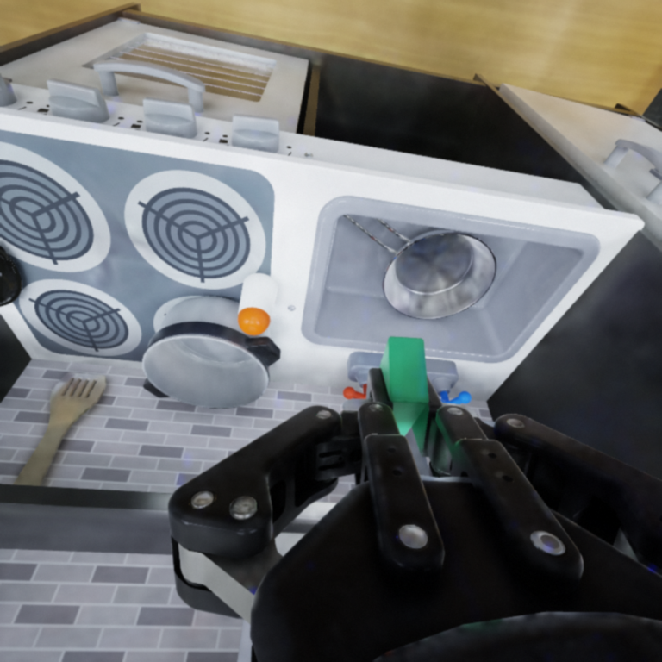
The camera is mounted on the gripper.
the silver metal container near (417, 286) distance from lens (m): 0.452
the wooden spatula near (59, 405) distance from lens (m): 0.403
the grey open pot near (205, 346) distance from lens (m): 0.424
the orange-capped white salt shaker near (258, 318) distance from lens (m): 0.315
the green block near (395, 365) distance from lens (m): 0.144
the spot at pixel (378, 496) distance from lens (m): 0.081
